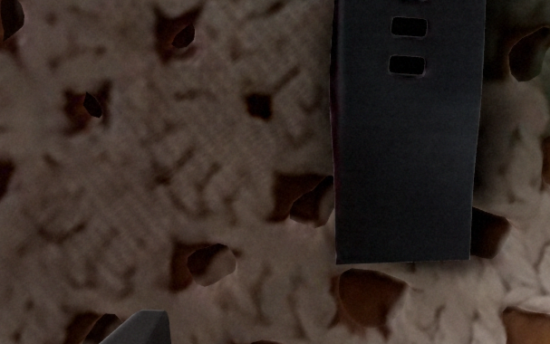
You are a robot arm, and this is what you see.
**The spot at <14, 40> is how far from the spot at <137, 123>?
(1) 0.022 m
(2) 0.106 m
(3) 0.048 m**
(1)

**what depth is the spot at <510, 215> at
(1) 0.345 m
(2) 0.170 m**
(2)

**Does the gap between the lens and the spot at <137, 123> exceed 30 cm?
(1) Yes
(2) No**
(2)

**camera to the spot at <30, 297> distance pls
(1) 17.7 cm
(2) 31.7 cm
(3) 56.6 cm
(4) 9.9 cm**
(1)

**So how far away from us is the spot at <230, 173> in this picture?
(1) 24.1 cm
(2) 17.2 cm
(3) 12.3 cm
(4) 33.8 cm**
(2)

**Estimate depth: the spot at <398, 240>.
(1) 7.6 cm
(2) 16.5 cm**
(2)

